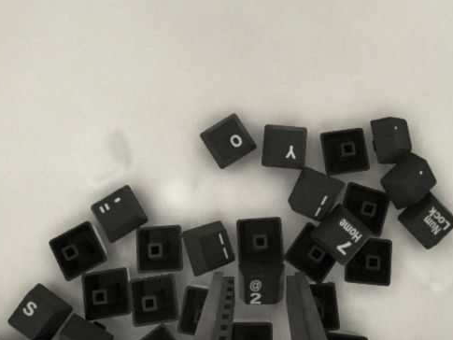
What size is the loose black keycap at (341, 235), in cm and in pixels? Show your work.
Real size ≈ 1.7 cm
Opposite edges: (324, 219), (358, 250)
Apparent size = √((358 − 324)² + (250 − 219)²) = 46 px
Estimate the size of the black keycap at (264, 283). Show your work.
Real size ≈ 1.8 cm
Opposite edges: (238, 283), (283, 283)
Apparent size = 283 − 238 = 45 px
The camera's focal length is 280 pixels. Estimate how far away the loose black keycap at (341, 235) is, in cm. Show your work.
Distance from the camera = focal length × real size ÷ apparent size = 280 × 1.7 ÷ 46 = 10.3 cm
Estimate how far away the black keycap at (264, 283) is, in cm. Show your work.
Distance from the camera = focal length × real size ÷ apparent size = 280 × 1.8 ÷ 45 = 11.2 cm
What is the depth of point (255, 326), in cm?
11.5
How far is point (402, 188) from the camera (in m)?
0.110
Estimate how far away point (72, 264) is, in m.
0.116
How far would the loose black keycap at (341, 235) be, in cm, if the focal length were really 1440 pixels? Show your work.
Distance from the camera = focal length × real size ÷ apparent size = 1440 × 1.7 ÷ 46 = 53.2 cm
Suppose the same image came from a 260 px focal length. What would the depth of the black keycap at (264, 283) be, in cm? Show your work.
Distance from the camera = focal length × real size ÷ apparent size = 260 × 1.8 ÷ 45 = 10.4 cm
